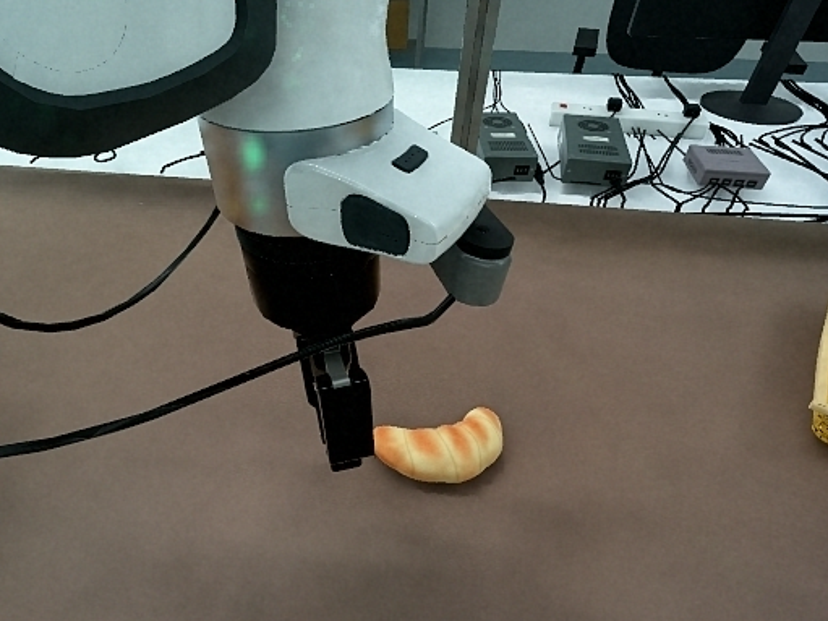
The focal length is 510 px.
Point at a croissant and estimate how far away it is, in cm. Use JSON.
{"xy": [454, 448], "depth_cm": 44.9}
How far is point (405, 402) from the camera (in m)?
0.536
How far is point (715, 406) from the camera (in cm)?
52.8
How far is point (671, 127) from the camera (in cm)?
102.5
